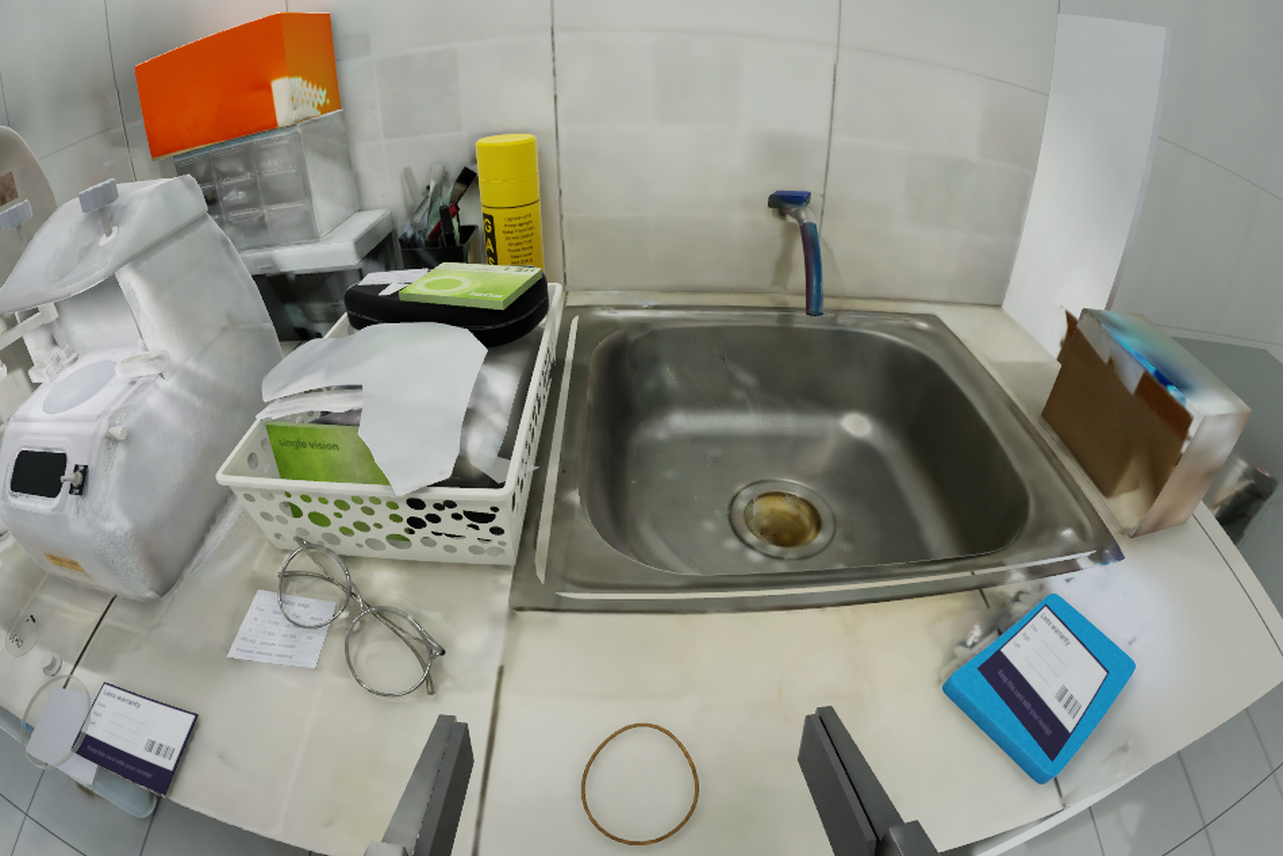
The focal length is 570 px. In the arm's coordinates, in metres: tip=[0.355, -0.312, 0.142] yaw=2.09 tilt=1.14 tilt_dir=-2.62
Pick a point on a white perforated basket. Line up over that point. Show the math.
White perforated basket: pixel (269, 518)
Going straight down, the gripper lands at: (626, 851)
Gap right in the picture ≈ -0.244 m
Gap up in the picture ≈ 0.192 m
Picture right, in the arm's axes = (cos(yaw), sin(yaw)) = (cos(2.09), sin(2.09)) = (-0.496, 0.868)
Picture up, in the arm's axes = (-sin(yaw), cos(yaw)) = (-0.868, -0.496)
Move = gap right × picture right + gap up × picture up = -0.244 × (-0.496, 0.868) + 0.192 × (-0.868, -0.496) = (-0.046, -0.307) m
Goal = tip + move = (0.355, -0.312) + (-0.046, -0.307) = (0.309, -0.619) m
Length of the move = √((-0.046)² + (-0.307)²) = 0.310 m
Already lined up (within 0.02 m)? 0.310 ≥ 0.02, so no
